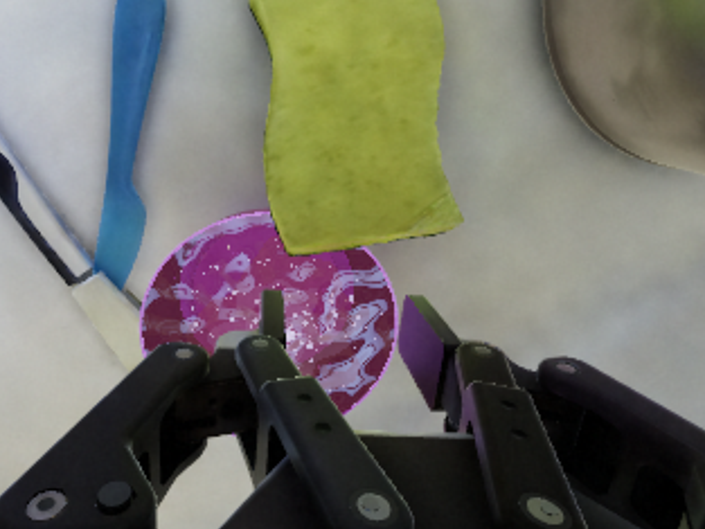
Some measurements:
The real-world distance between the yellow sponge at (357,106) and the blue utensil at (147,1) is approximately 104 mm.
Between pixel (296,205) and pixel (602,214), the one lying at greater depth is pixel (602,214).
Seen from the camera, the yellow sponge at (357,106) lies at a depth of 193 mm.
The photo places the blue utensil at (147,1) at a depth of 197 mm.
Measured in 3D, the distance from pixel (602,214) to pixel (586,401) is 196 mm.
